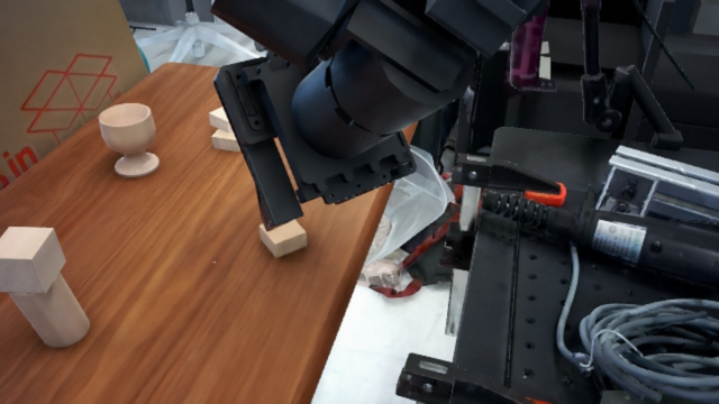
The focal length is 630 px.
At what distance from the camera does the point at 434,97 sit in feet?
0.965

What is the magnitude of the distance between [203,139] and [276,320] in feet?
0.908

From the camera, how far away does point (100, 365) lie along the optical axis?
416 mm

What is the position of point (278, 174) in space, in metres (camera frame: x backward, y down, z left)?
(-0.388, -0.017, 0.050)

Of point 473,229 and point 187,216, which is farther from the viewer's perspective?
point 473,229

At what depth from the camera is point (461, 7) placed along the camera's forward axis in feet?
0.850

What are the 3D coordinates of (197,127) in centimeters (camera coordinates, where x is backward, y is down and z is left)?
(-67.9, -8.1, 17.5)

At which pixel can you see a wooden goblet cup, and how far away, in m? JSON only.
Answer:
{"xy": [134, 120], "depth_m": 0.603}

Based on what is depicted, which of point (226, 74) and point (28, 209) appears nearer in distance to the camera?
point (226, 74)

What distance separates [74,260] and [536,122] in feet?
4.532

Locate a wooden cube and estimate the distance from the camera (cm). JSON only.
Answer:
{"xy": [23, 258], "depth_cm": 36.8}

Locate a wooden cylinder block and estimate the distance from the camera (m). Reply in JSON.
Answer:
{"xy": [55, 306], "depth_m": 0.402}

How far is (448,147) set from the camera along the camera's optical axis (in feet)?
6.853

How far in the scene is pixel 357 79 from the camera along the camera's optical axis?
302 mm

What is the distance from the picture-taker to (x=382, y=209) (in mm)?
576

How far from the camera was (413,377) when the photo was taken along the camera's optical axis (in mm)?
398

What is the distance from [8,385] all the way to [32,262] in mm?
95

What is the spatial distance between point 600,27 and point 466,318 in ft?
5.077

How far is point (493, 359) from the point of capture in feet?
1.510

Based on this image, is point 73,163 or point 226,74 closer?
point 226,74
